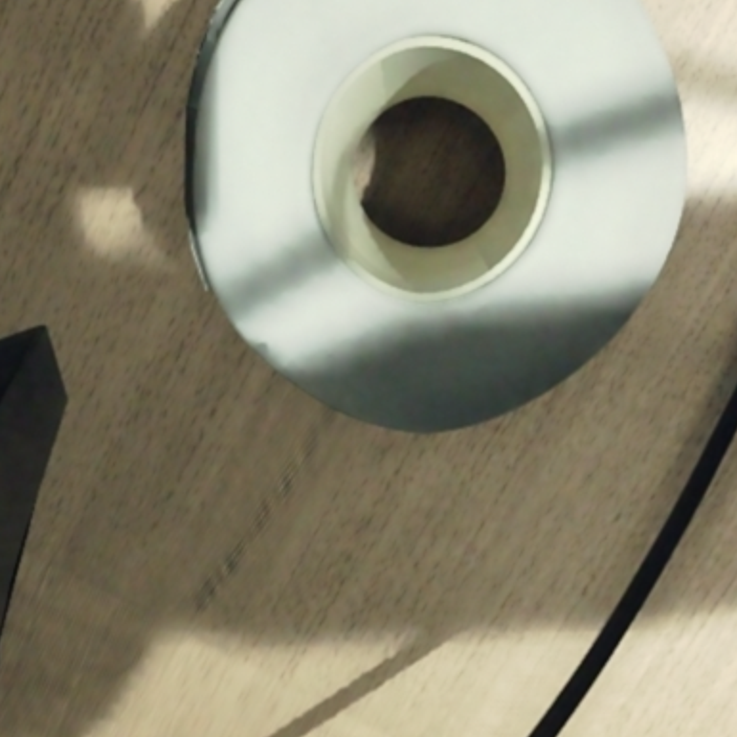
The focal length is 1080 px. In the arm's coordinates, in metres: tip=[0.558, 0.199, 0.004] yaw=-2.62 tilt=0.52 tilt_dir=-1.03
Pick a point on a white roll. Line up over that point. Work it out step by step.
White roll: at (412, 10)
Going straight down, the gripper lands at: (476, 317)
Offset right in the picture ≈ -0.009 m
Offset up in the picture ≈ 0.045 m
Picture right, in the arm's axes = (cos(yaw), sin(yaw)) = (cos(-2.62), sin(-2.62)) = (-0.867, -0.498)
Picture up, in the arm's axes = (-sin(yaw), cos(yaw)) = (0.498, -0.867)
Move = offset right * picture right + offset up * picture up = -0.009 * (-0.867, -0.498) + 0.045 * (0.498, -0.867) = (0.030, -0.035) m
Target = tip + move = (0.558, 0.199) + (0.030, -0.035) = (0.588, 0.164) m
Distance to move = sqrt(0.030^2 + (-0.035)^2) = 0.046 m
Lined up before moving (within 0.02 m)? 0.046 >= 0.02, so no
